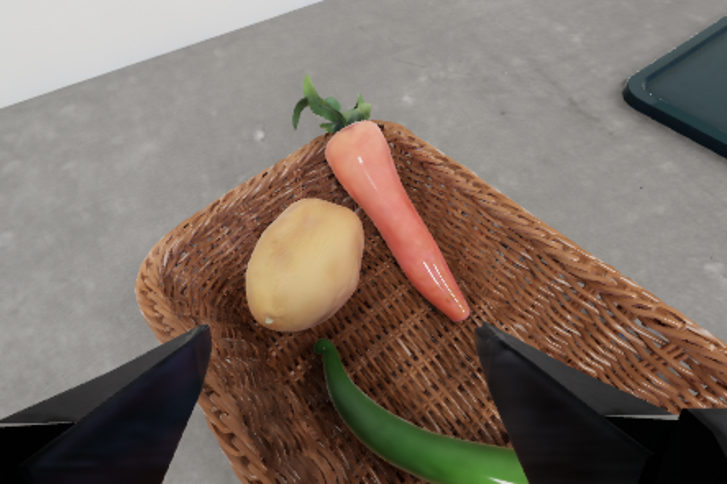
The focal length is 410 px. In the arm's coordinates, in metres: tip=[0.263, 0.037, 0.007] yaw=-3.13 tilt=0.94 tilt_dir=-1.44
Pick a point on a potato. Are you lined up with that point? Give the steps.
Potato: pixel (324, 242)
Going straight down, the gripper lands at: (375, 406)
Offset right in the image ≈ -0.020 m
Offset up in the image ≈ 0.076 m
Image right, in the arm's axes = (cos(yaw), sin(yaw)) = (cos(-3.13), sin(-3.13)) = (-1.000, -0.012)
Image up, in the arm's axes = (-sin(yaw), cos(yaw)) = (0.012, -1.000)
Move = offset right · image right + offset up · image up = -0.020 · (-1.000, -0.012) + 0.076 · (0.012, -1.000) = (0.021, -0.076) m
Goal = tip + move = (0.263, 0.037) + (0.021, -0.076) = (0.284, -0.039) m
Length of the move = √(0.021² + (-0.076)²) = 0.079 m
Lined up (within 0.02 m)? 0.079 ≥ 0.02, so no
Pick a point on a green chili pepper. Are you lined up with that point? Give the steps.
Green chili pepper: pixel (411, 447)
Going straight down, the gripper lands at: (375, 406)
Offset right in the image ≈ 0.019 m
Offset up in the image ≈ -0.025 m
Image right, in the arm's axes = (cos(yaw), sin(yaw)) = (cos(-3.13), sin(-3.13)) = (-1.000, -0.012)
Image up, in the arm's axes = (-sin(yaw), cos(yaw)) = (0.012, -1.000)
Move = offset right · image right + offset up · image up = 0.019 · (-1.000, -0.012) + (-0.025) · (0.012, -1.000) = (-0.019, 0.025) m
Goal = tip + move = (0.263, 0.037) + (-0.019, 0.025) = (0.244, 0.062) m
Length of the move = √((-0.019)² + 0.025²) = 0.031 m
Lined up (within 0.02 m)? 0.031 ≥ 0.02, so no
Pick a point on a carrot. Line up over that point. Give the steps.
Carrot: pixel (371, 182)
Going straight down, the gripper lands at: (375, 406)
Offset right in the image ≈ 0.007 m
Offset up in the image ≈ 0.117 m
Image right, in the arm's axes = (cos(yaw), sin(yaw)) = (cos(-3.13), sin(-3.13)) = (-1.000, -0.012)
Image up, in the arm's axes = (-sin(yaw), cos(yaw)) = (0.012, -1.000)
Move = offset right · image right + offset up · image up = 0.007 · (-1.000, -0.012) + 0.117 · (0.012, -1.000) = (-0.006, -0.117) m
Goal = tip + move = (0.263, 0.037) + (-0.006, -0.117) = (0.257, -0.080) m
Length of the move = √((-0.006)² + (-0.117)²) = 0.117 m
Lined up before the move (within 0.02 m)? 0.117 ≥ 0.02, so no
